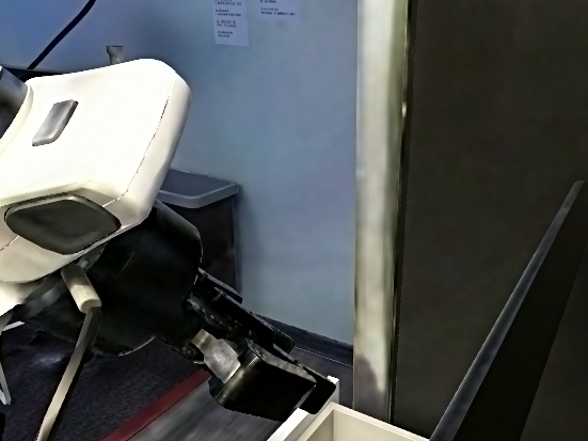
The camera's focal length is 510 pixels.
1. In this image, is pixel (433,426) over 50 cm away from the camera? Write 1 for yes and 0 for no.
1
2. In this image, is pixel (59,435) over 350 cm away from the camera? Write 1 for yes and 0 for no.
0
3. In this image, is pixel (575,251) over 70 cm away from the camera? Write 1 for yes and 0 for no.
0
4. In this image, is pixel (336,47) over 100 cm away from the camera? Write 1 for yes and 0 for no.
1
5. In this image, is pixel (569,47) over 30 cm away from the camera? Write 1 for yes and 0 for no.
1
6. In this image, is pixel (298,188) over 90 cm away from the camera? Write 1 for yes and 0 for no.
1
